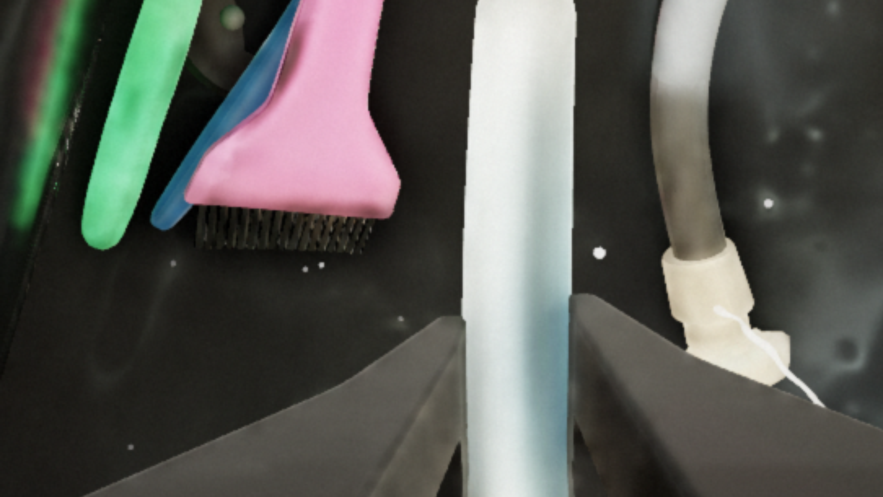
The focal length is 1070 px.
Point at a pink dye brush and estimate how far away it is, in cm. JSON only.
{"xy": [341, 155], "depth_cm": 30.7}
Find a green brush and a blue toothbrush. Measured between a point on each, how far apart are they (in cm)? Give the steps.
Green brush: at (124, 142), depth: about 29.0 cm
Blue toothbrush: at (173, 212), depth: about 30.6 cm
Difference across the image: about 2.0 cm
Depth difference = 30.6 - 29.0 = 1.6 cm
Distance = sqrt(difference across the image^2 + depth difference^2) = sqrt(2.0^2 + 1.6^2) = 2.6 cm
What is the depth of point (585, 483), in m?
0.100
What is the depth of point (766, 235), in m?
0.337
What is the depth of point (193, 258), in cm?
32.3
